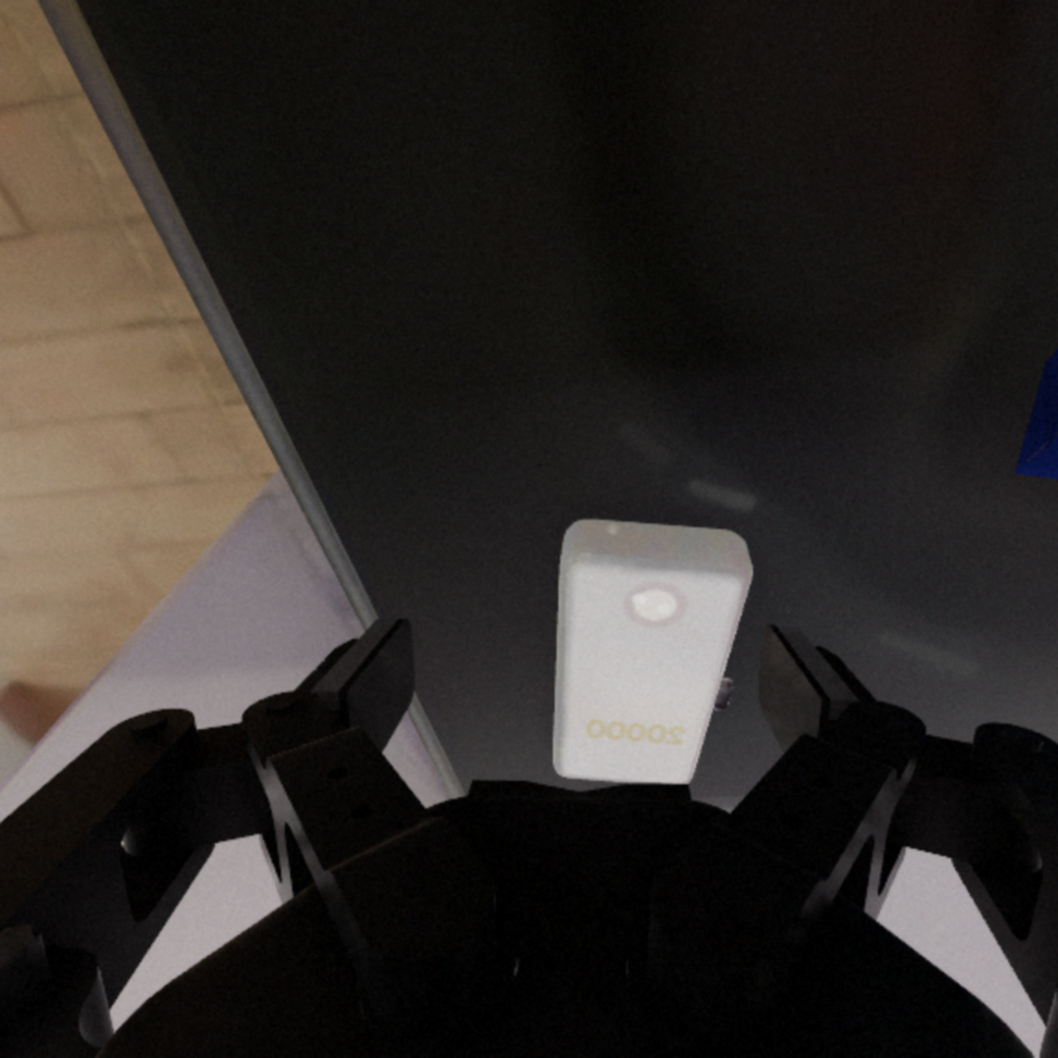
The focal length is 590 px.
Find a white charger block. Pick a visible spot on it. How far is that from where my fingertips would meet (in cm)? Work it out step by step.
Where the fingertips would meet: at (586, 648), depth ≈ 15.0 cm
White charger block: at (665, 647), depth ≈ 23.9 cm
Forward = object depth − fingertip depth = 23.9 − 15.0 = 8.9 cm
Right of the fingertips ≈ 3.2 cm
Down from the fingertips ≈ 1.8 cm
Total distance = √(forward² + right² + down²) = √(8.9² + 3.2² + 1.8²) = 9.6 cm
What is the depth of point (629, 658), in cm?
24.5
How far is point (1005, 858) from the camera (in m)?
0.091
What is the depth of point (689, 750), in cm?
28.2
